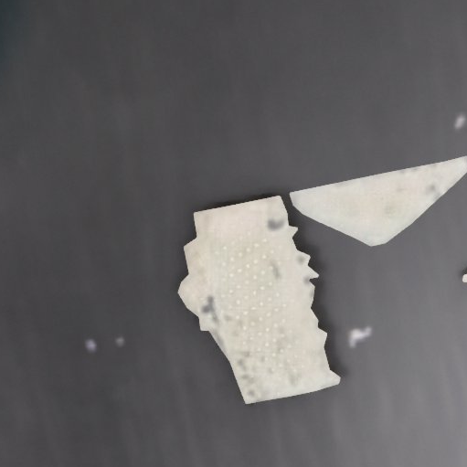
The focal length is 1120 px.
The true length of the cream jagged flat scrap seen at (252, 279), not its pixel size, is 4.8 cm.
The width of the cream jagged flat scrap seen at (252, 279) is 2.9 cm.
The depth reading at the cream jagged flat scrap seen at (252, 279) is 26.7 cm.
